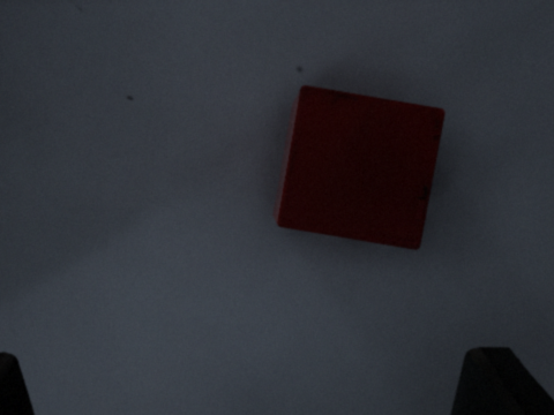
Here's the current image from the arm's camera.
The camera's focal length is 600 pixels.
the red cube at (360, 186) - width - 2.0 inches
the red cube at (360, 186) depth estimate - 8.1 inches
